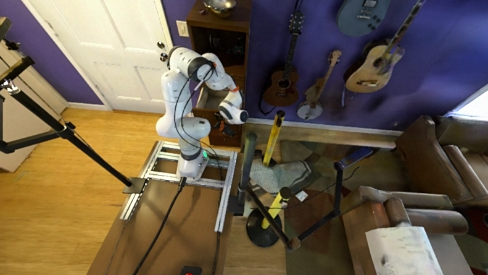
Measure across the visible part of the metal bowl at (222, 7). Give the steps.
True size ≈ 17.0 cm
Opposite edges: (205, 6), (235, 6)
Size in the image = 235 - 205 = 30 px
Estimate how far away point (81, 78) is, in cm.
200.2
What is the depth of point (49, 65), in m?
1.88
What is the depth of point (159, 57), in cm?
177.9
